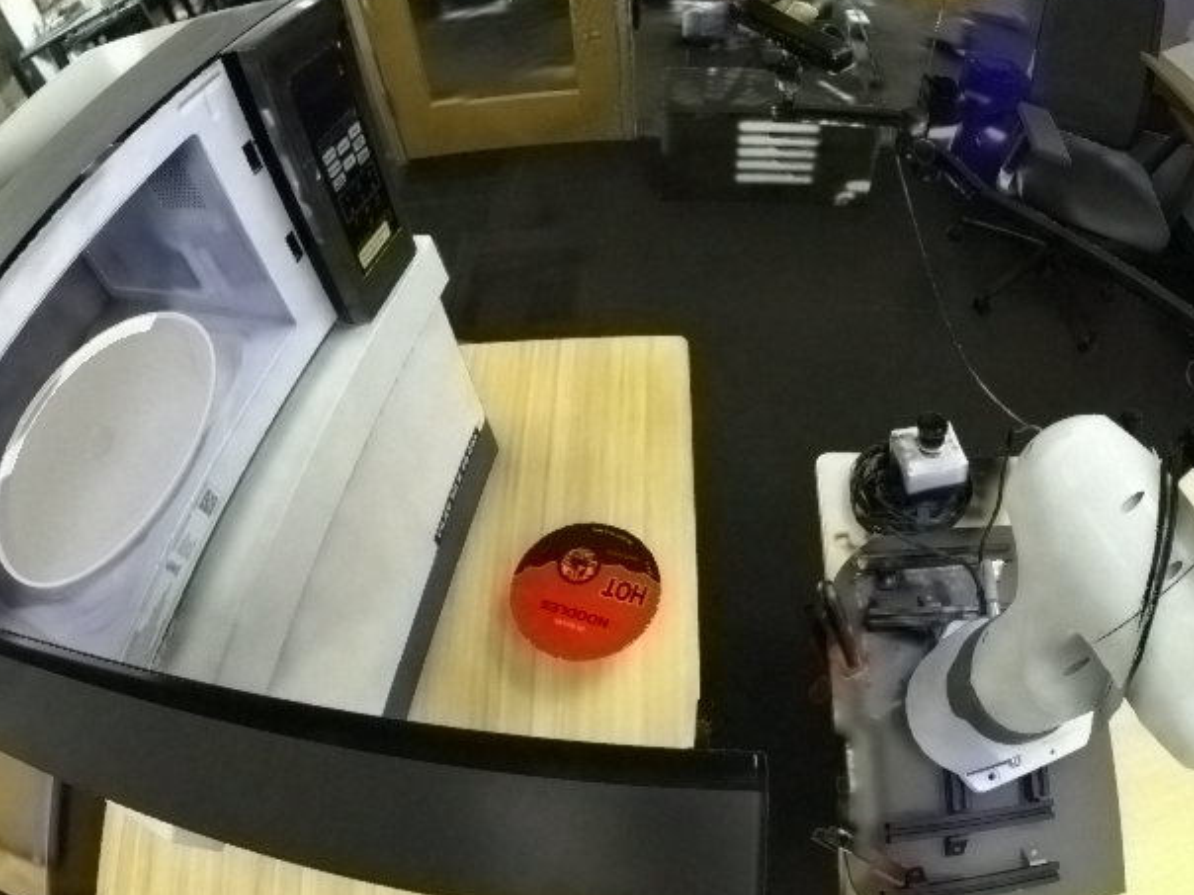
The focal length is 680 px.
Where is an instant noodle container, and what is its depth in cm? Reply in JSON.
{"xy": [562, 609], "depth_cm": 62.4}
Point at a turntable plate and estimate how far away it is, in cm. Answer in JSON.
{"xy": [89, 455], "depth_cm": 38.1}
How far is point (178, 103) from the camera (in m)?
0.259
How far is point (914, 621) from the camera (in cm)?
70.3
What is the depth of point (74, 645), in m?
0.316
